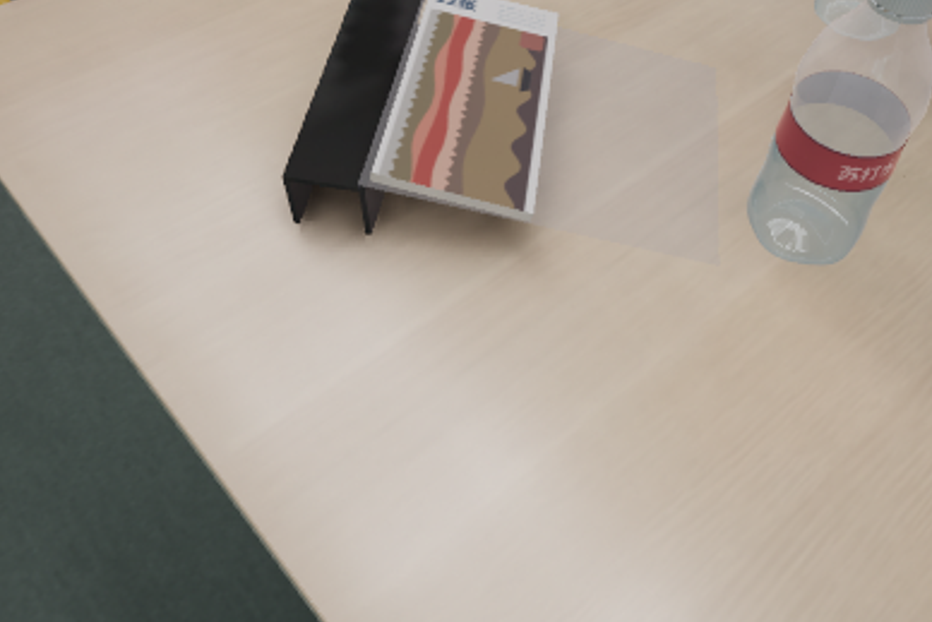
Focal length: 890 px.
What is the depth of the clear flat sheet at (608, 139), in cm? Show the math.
Real size ≈ 10.4 cm
Edge pixels: (545, 125), (718, 164)
Size in the image = √((718 − 545)² + (164 − 125)²) = 177 px
Depth = focal length × real size ÷ size in the image = 890 × 10.4 ÷ 177 = 52.3 cm
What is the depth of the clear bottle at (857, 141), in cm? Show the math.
Real size ≈ 5.8 cm
Edge pixels: (783, 113), (899, 158)
Size in the image = √((899 − 783)² + (158 − 113)²) = 124 px
Depth = focal length × real size ÷ size in the image = 890 × 5.8 ÷ 124 = 41.6 cm
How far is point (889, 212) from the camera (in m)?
0.51
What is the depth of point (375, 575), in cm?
36.0
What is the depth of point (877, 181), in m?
0.43
